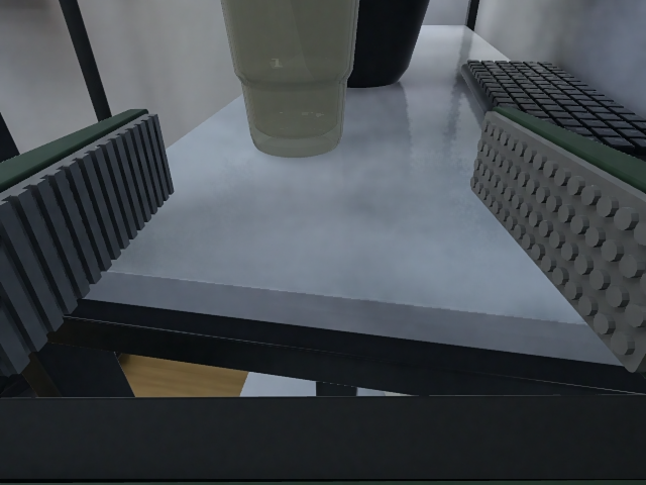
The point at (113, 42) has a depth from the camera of 118.7 cm.
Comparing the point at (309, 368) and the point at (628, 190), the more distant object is the point at (309, 368).
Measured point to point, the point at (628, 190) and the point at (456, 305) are 9.7 cm apart.
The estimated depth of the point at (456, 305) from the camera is 14.6 cm.
